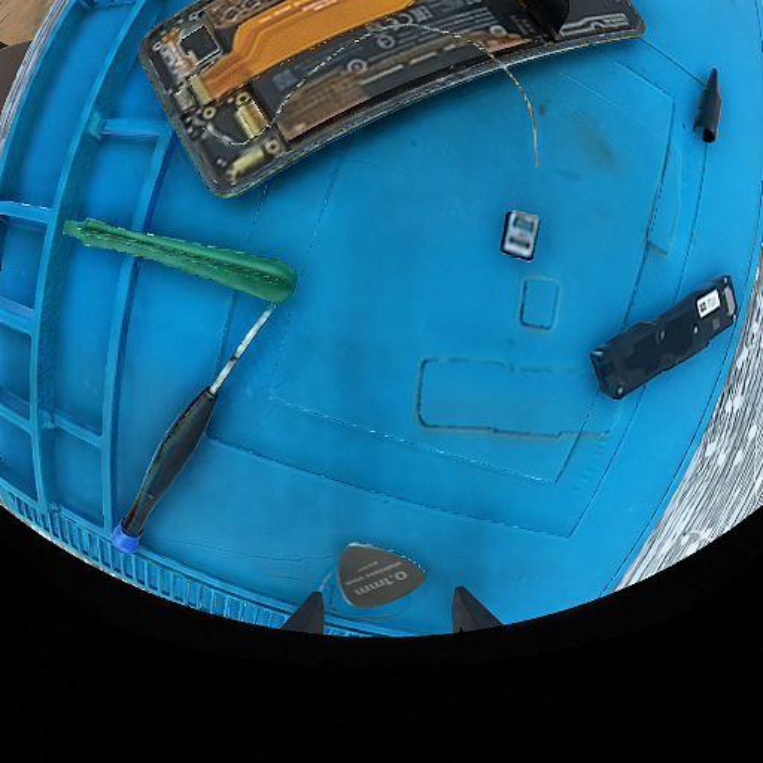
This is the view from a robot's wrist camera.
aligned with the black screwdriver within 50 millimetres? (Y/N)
N

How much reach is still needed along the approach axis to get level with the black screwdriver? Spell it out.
five millimetres

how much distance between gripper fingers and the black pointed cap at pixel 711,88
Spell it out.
two hundred thirty millimetres

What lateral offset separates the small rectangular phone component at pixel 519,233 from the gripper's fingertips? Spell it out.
thirty-eight millimetres to the right

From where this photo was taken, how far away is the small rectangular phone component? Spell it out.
one hundred three millimetres

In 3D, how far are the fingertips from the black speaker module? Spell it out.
one hundred twenty-four millimetres

